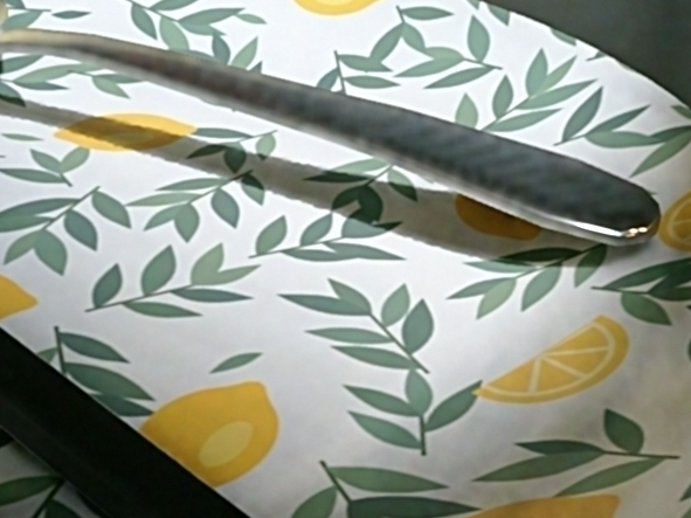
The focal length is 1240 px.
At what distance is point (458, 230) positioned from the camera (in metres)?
0.182

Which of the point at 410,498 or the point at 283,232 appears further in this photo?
the point at 283,232

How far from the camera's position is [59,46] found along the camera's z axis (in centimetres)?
19.0

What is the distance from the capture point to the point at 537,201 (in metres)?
0.164

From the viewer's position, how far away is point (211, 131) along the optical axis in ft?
0.683

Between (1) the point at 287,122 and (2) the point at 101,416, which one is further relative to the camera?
(1) the point at 287,122

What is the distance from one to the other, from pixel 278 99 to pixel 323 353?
4.2 cm

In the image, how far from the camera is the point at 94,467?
0.126m

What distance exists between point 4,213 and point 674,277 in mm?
94

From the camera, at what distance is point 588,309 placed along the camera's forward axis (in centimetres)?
15.8

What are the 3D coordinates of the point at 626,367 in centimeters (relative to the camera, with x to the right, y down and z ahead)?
(3.3, 1.3, 14.4)

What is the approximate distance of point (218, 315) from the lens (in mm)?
161

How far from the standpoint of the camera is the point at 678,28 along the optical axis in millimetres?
270

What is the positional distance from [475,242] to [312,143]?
4.0 centimetres

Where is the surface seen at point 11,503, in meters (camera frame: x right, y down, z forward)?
(-0.034, 0.025, 0.130)

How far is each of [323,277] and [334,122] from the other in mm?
22

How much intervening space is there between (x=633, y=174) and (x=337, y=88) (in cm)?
6.1

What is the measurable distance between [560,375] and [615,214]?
0.091 ft

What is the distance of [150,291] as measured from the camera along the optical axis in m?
0.165

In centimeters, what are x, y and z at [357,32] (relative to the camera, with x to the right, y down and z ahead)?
(0.2, -4.2, 22.9)
